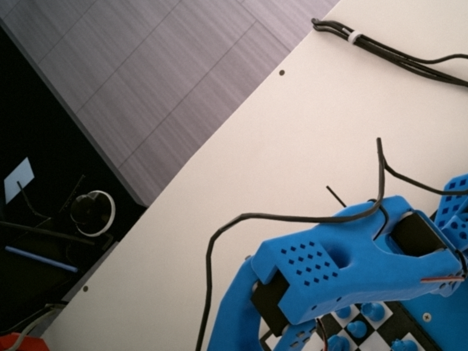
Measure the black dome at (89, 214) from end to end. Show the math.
Real size ~ 5.1 cm
Edges: (75, 223), (113, 201)
Size in the image = sqrt((113 - 75)**2 + (223 - 201)**2) = 44 px
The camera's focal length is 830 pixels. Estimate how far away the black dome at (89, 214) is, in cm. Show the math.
Depth = focal length * real size / size in the image = 830 * 5.1 / 44 = 96.2 cm
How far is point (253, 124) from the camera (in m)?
0.869
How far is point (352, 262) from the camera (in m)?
0.512
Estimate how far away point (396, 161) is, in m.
0.791
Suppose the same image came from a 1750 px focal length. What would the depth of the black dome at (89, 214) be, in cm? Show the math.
Depth = focal length * real size / size in the image = 1750 * 5.1 / 44 = 202.8 cm
